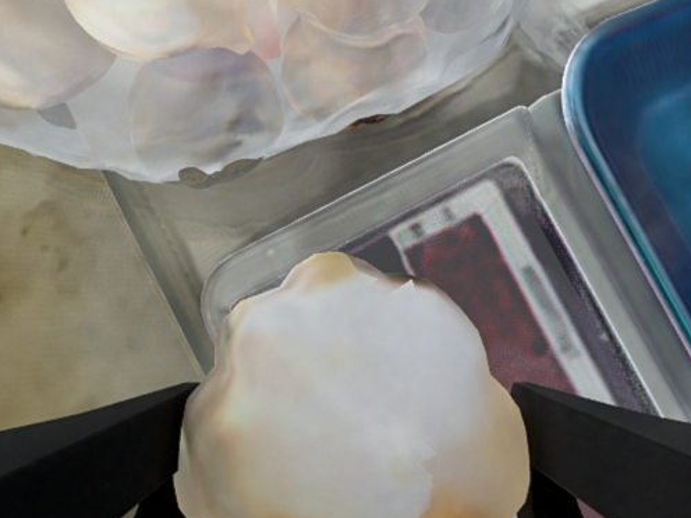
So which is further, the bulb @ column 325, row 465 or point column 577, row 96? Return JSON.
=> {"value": "point column 577, row 96"}
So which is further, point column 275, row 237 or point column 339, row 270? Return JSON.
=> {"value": "point column 275, row 237"}
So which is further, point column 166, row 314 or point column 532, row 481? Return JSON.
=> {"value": "point column 166, row 314"}
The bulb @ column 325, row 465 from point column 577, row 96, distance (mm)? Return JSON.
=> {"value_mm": 126}
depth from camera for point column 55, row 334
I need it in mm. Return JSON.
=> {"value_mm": 231}
